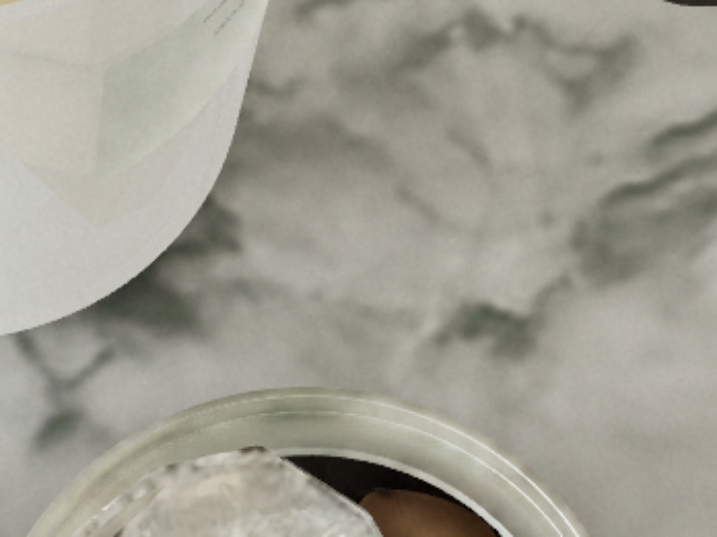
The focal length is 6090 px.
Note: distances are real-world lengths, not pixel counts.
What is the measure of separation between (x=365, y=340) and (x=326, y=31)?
0.050m

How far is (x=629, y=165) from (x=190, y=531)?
11.3 cm

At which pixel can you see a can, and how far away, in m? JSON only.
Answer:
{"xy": [456, 457], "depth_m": 0.812}

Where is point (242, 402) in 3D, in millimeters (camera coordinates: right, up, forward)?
(-16, -18, 812)

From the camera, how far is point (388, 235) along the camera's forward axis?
0.887 m

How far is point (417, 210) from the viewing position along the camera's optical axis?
2.914 ft

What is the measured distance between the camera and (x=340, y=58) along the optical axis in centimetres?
89.8

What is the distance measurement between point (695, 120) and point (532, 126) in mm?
24

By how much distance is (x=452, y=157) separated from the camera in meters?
0.892

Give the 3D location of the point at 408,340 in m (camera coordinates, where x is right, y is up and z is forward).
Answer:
(0.007, -0.010, 0.880)

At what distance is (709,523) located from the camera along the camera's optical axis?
87.0 centimetres

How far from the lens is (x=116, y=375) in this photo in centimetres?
87.7

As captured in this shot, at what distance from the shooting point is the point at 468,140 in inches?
35.15

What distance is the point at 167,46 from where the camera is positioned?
788 millimetres
